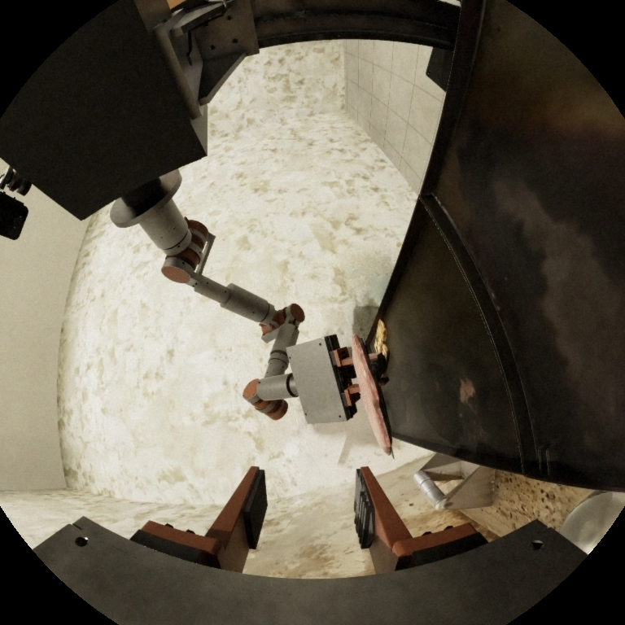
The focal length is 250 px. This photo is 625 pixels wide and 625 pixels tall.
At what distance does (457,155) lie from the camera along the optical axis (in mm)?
162

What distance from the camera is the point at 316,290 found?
1319 mm

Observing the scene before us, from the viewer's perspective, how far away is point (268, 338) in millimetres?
791

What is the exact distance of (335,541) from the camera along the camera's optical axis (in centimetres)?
45.6

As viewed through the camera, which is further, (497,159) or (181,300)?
(181,300)

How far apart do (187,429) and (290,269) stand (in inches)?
40.07

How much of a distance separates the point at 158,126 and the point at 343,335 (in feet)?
3.63

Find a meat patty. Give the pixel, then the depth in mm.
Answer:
(362, 365), 197 mm

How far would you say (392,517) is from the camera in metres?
0.07

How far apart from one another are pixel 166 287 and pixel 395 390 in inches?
57.17

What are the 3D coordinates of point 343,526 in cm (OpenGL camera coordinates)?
(8.7, -61.0, -53.6)

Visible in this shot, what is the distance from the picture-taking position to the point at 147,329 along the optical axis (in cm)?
131.5

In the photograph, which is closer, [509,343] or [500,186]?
[500,186]

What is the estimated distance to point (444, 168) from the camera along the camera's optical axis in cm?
18.7

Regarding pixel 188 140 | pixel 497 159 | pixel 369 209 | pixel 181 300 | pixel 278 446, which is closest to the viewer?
pixel 497 159

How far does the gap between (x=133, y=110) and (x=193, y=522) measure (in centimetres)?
121.2

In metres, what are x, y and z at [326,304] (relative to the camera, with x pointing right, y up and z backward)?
(0.072, 0.039, -1.285)

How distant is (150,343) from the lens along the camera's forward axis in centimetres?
127.9
